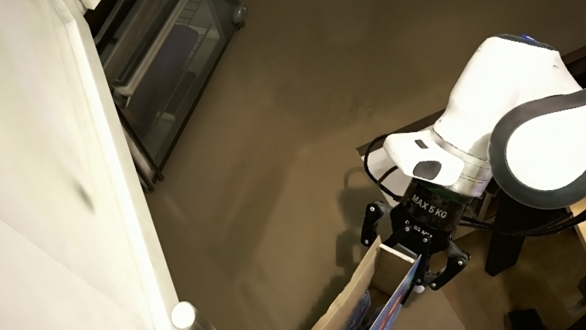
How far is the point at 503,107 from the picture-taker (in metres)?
0.583

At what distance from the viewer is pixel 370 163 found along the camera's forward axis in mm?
1099

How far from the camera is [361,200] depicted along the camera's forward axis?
96.0 cm

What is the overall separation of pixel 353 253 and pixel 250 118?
340 millimetres

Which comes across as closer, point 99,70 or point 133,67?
point 99,70

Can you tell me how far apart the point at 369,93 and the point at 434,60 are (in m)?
0.149

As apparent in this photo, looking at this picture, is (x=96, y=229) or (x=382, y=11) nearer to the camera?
(x=96, y=229)

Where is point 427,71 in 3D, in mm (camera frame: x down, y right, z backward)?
(-183, 263, -1084)

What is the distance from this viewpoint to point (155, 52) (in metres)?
0.824

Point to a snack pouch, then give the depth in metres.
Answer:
(360, 312), 0.766 metres

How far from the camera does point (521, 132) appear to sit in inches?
19.46

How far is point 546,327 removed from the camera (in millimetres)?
1683

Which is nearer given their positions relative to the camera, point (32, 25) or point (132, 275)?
point (132, 275)

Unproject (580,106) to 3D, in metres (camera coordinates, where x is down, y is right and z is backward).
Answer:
(-0.050, 0.247, -0.474)

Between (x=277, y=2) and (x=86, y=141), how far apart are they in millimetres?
893

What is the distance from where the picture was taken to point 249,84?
112.2 cm

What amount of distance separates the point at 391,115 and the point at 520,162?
21.89 inches

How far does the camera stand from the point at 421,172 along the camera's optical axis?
61.1 cm
